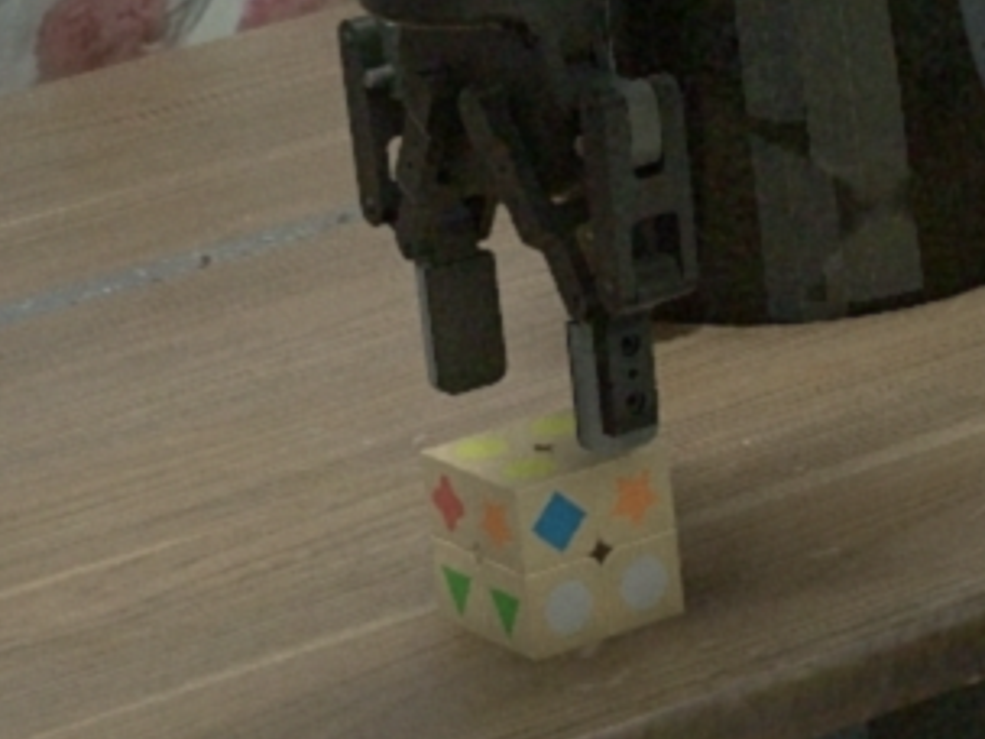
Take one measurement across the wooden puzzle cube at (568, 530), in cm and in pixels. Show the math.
Real size ≈ 6.9 cm
Edges: (431, 547), (673, 518)
Apparent size = √((673 - 431)² + (547 - 518)²) = 244 px
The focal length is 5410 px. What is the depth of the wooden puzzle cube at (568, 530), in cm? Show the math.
Depth = focal length · real size / apparent size = 5410 · 6.9 / 244 = 153.0 cm
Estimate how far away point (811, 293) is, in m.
1.72
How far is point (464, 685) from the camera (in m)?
1.45
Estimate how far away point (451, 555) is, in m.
1.49
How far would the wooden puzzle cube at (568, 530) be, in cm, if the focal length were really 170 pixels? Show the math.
Depth = focal length · real size / apparent size = 170 · 6.9 / 244 = 4.8 cm
